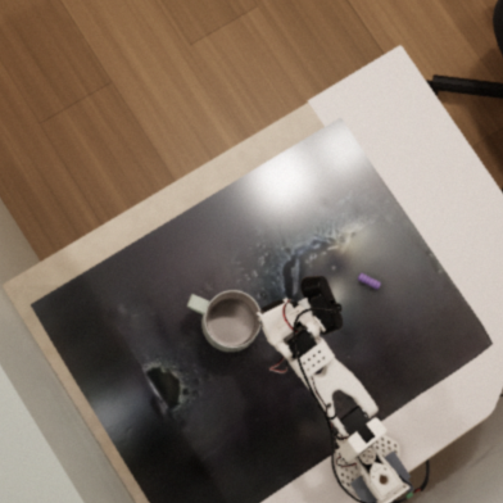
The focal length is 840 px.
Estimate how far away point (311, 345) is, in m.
1.078
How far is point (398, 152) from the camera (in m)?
1.419
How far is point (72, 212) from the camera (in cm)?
212.4
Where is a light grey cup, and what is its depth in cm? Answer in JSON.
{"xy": [222, 312], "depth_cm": 134.8}
